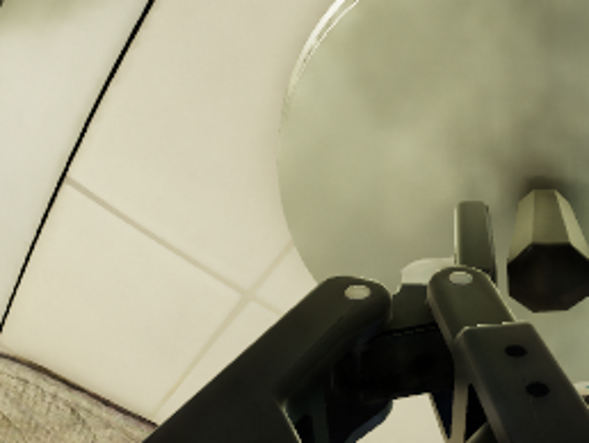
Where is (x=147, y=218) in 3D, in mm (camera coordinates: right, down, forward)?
(-52, -1, 239)

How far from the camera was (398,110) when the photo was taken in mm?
178

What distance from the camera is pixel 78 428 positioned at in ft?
1.054

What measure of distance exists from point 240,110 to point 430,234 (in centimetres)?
6.8

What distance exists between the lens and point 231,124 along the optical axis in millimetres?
210

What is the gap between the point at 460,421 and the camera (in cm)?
10.4

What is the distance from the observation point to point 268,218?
0.749ft

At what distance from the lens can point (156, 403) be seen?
0.993ft

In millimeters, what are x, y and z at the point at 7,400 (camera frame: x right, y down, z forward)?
(-145, 89, 318)

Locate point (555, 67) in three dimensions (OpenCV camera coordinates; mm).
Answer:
(65, -38, 160)

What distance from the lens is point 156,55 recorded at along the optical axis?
0.202m

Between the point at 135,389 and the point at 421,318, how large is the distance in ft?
0.689

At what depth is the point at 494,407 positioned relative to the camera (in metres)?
0.084

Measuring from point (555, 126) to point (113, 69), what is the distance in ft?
0.432

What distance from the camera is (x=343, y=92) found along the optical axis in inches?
7.04
